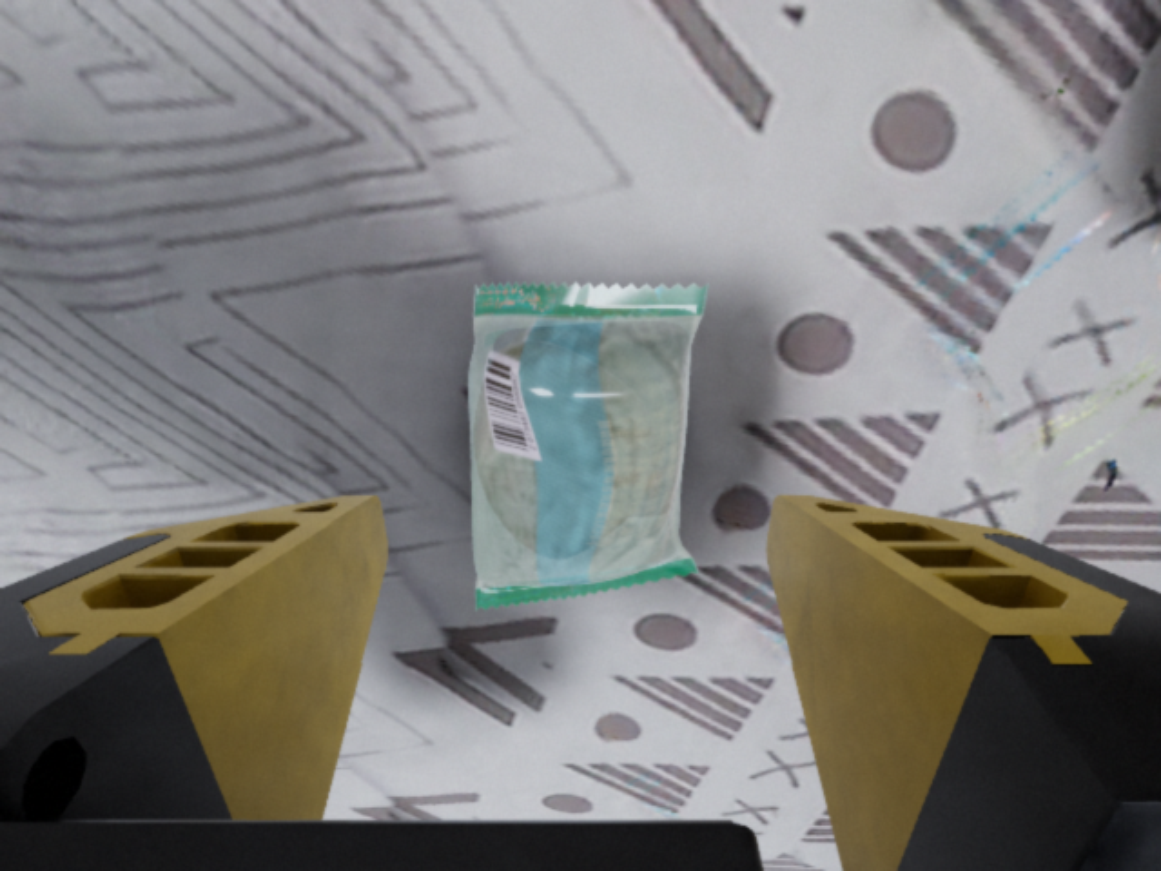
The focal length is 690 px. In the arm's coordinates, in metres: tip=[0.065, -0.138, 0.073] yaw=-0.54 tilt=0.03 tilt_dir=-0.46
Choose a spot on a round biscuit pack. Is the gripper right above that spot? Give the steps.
Round biscuit pack: pixel (539, 412)
Where the gripper would land: (575, 480)
Offset right in the picture ≈ -0.006 m
Offset up in the picture ≈ 0.016 m
Picture right, in the arm's axes = (cos(yaw), sin(yaw)) = (cos(-0.54), sin(-0.54)) = (0.858, -0.514)
Picture up, in the arm's axes = (-sin(yaw), cos(yaw)) = (0.514, 0.858)
Move = offset right × picture right + offset up × picture up = -0.006 × (0.858, -0.514) + 0.016 × (0.514, 0.858) = (0.003, 0.017) m
Goal = tip + move = (0.065, -0.138) + (0.003, 0.017) = (0.068, -0.121) m
Distance to move = √(0.003² + 0.017²) = 0.017 m
Lined up (within 0.02 m)? 0.017 < 0.02, so yes
